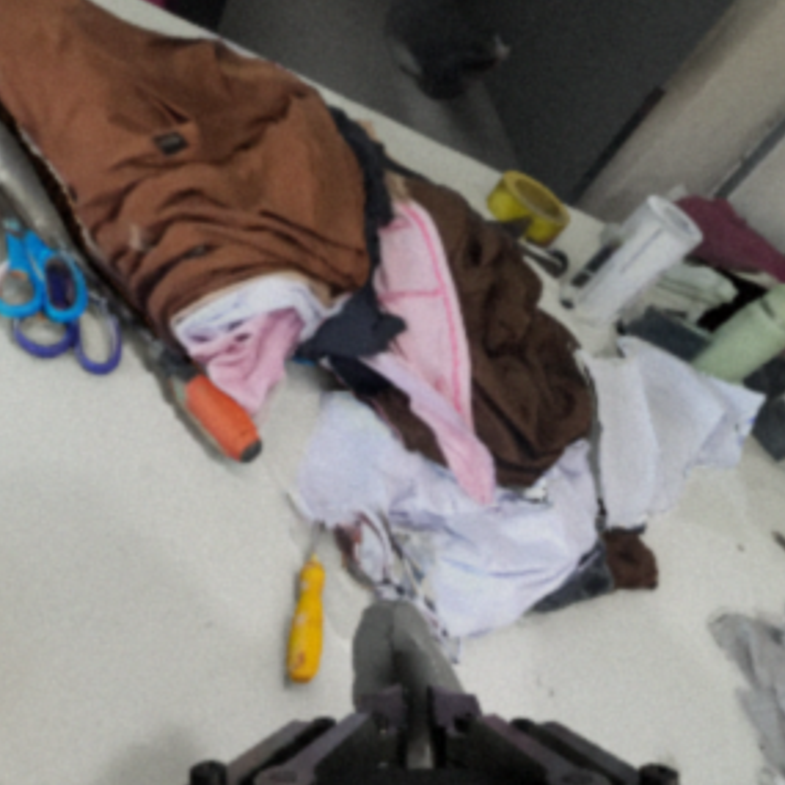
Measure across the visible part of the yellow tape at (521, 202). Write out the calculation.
Real size ≈ 12.0 cm
Opposite edges: (496, 184), (561, 232)
Size in the image = √((561 − 496)² + (232 − 184)²) = 81 px
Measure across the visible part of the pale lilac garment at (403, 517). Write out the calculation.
Real size ≈ 25.5 cm
Opposite edges: (281, 492), (583, 554)
Size in the image = √((583 − 281)² + (554 − 492)²) = 308 px
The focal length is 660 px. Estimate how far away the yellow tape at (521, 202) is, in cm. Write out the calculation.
Depth = focal length × real size / size in the image = 660 × 12.0 / 81 = 97.8 cm
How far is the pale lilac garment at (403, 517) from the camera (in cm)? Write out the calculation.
Depth = focal length × real size / size in the image = 660 × 25.5 / 308 = 54.6 cm
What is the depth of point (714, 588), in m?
0.738
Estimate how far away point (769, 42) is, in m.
1.196
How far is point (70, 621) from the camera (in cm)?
38.5
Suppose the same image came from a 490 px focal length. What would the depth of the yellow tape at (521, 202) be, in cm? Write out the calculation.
Depth = focal length × real size / size in the image = 490 × 12.0 / 81 = 72.6 cm
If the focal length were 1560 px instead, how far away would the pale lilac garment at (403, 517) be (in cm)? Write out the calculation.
Depth = focal length × real size / size in the image = 1560 × 25.5 / 308 = 129.2 cm
